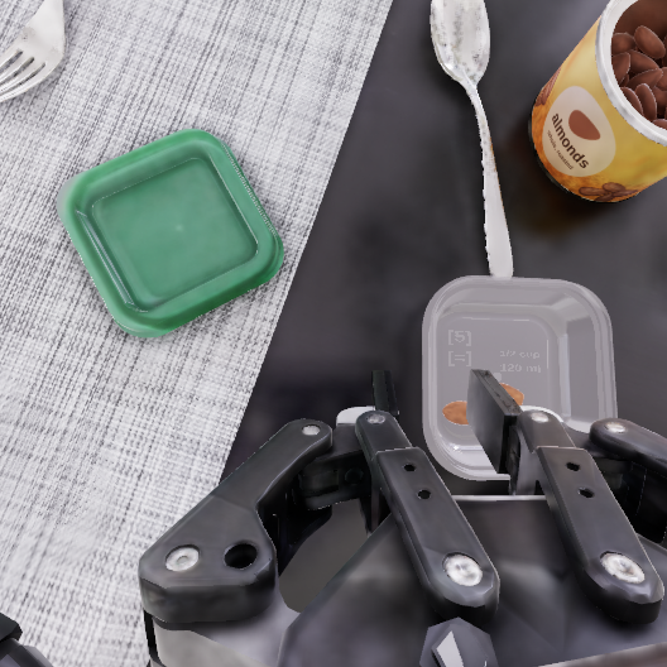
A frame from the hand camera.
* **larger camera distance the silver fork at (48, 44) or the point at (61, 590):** silver fork at (48, 44)
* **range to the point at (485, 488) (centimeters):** 22.2
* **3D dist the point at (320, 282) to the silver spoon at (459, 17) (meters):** 0.175
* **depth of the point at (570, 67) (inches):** 8.3
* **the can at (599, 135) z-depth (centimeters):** 20.3
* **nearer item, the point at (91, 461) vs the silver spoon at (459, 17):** point at (91, 461)
